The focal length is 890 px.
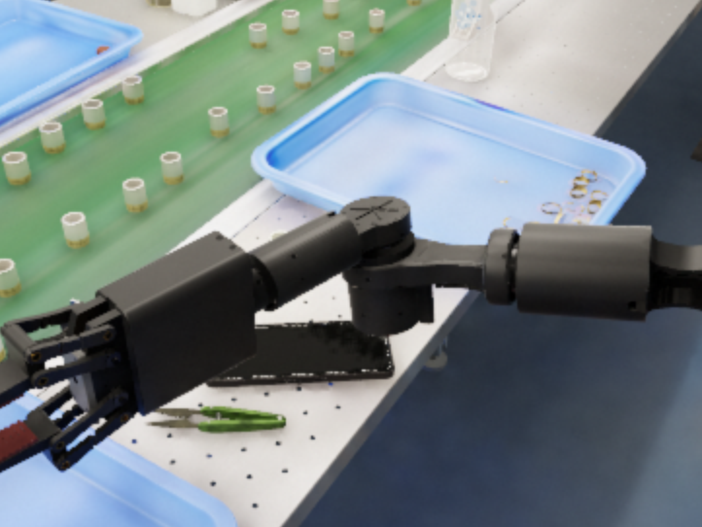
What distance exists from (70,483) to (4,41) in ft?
2.72

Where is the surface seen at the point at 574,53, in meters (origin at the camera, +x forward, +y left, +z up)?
(1.330, -0.336, 0.315)

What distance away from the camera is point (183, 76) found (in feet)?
4.13

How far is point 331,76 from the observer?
126.0 cm

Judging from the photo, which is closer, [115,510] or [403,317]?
[115,510]

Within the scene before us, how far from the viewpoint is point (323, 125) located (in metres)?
1.09

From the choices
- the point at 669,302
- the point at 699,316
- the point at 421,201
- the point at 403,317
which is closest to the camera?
the point at 669,302

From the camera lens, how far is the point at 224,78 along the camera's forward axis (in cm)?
125.8

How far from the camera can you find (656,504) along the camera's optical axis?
5.108 feet

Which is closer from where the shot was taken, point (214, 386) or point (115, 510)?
point (115, 510)

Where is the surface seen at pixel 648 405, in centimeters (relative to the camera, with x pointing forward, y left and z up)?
(174.8, -59.6, -28.4)

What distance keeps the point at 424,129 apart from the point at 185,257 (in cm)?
60.2

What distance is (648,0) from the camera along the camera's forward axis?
4.938 feet

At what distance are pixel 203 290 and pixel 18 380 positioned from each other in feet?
0.40

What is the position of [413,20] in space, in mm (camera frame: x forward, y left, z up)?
(1426, -100, 388)

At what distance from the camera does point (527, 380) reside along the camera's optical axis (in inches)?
70.69

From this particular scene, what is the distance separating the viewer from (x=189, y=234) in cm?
95.3

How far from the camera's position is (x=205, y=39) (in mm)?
1340

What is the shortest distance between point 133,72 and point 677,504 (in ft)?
3.83

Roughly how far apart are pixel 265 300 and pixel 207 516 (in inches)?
6.24

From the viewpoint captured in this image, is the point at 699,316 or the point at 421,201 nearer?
the point at 421,201

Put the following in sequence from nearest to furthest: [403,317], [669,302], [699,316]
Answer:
1. [669,302]
2. [403,317]
3. [699,316]

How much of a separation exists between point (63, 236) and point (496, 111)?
0.53 m
